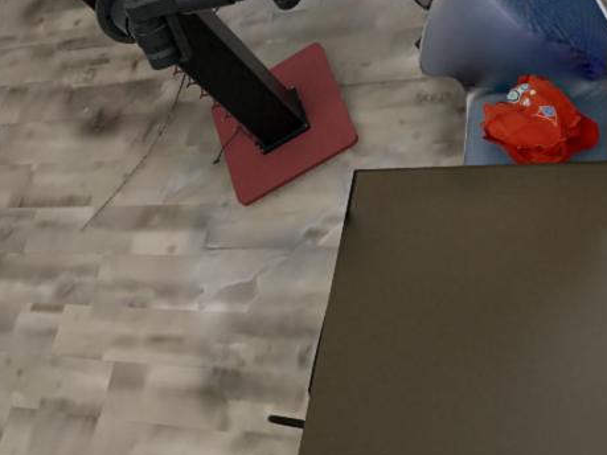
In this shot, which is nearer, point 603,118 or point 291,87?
point 603,118

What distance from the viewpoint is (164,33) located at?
2265 millimetres

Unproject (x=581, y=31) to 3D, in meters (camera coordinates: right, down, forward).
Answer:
(0.655, -0.463, 2.268)

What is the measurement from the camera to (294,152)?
10.695 ft

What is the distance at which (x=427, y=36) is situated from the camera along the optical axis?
7.663 ft

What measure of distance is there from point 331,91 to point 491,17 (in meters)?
1.04

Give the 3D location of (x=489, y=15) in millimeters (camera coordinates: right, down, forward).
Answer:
(445, -507, 2302)

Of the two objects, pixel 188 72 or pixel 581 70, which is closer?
pixel 581 70

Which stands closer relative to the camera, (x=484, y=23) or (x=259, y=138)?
(x=484, y=23)

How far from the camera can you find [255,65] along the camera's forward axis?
308.8cm

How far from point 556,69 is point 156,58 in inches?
38.43

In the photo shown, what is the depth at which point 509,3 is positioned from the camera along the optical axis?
225.5cm

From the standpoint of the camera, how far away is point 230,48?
9.565ft

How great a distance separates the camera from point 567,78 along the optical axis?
2.38m

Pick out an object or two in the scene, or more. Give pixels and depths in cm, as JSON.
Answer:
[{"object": "red printed shirt", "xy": [534, 128], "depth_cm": 227.2}]

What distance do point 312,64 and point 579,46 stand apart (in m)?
1.25

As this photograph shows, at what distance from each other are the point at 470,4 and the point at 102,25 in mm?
915

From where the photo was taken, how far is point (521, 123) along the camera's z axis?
7.475 feet
